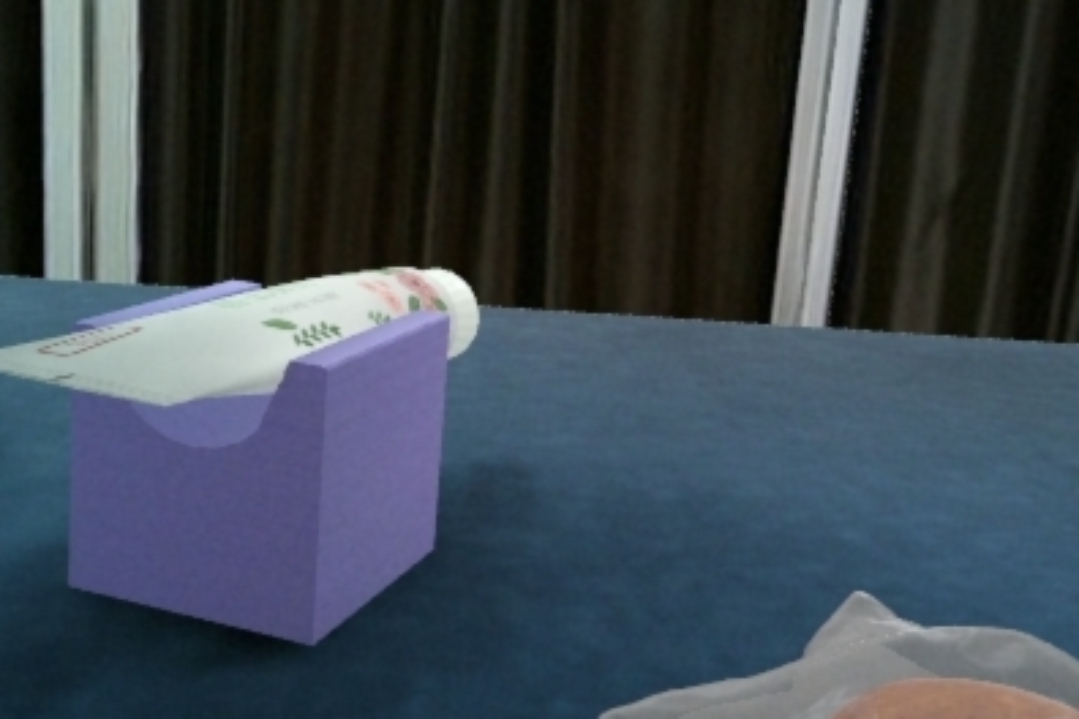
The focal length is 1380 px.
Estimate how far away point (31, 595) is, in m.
0.353
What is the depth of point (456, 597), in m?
0.374
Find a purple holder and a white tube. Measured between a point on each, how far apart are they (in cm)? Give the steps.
Purple holder: at (366, 439), depth: about 34.9 cm
White tube: at (301, 314), depth: about 35.5 cm
Difference in the image plane: about 3.6 cm
Depth difference = 35.5 - 34.9 = 0.6 cm
Straight-line distance = sqrt(difference in the image plane^2 + depth difference^2) = sqrt(3.6^2 + 0.6^2) = 3.6 cm
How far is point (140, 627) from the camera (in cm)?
34.0
